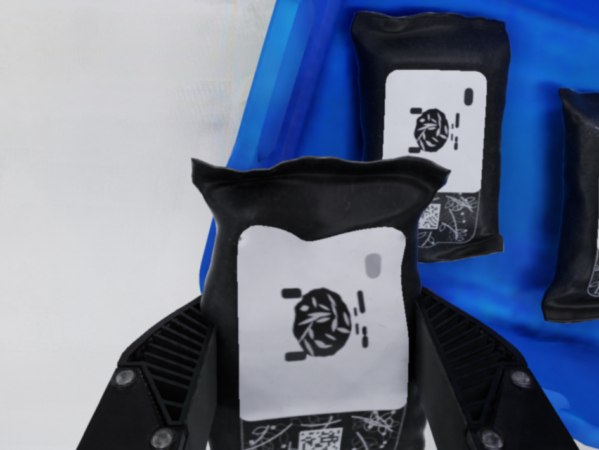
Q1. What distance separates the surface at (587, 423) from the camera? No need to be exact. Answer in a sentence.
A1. Seen from the camera, the surface at (587, 423) lies at a depth of 22 cm.

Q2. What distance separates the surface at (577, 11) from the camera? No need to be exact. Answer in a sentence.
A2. Seen from the camera, the surface at (577, 11) lies at a depth of 25 cm.

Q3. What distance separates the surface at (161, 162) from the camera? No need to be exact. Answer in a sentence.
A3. Seen from the camera, the surface at (161, 162) lies at a depth of 31 cm.

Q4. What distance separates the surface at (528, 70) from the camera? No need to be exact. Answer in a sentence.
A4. Seen from the camera, the surface at (528, 70) lies at a depth of 26 cm.

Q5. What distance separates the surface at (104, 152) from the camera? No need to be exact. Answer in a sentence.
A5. Seen from the camera, the surface at (104, 152) lies at a depth of 31 cm.

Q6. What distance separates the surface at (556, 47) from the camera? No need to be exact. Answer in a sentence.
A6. Seen from the camera, the surface at (556, 47) lies at a depth of 26 cm.

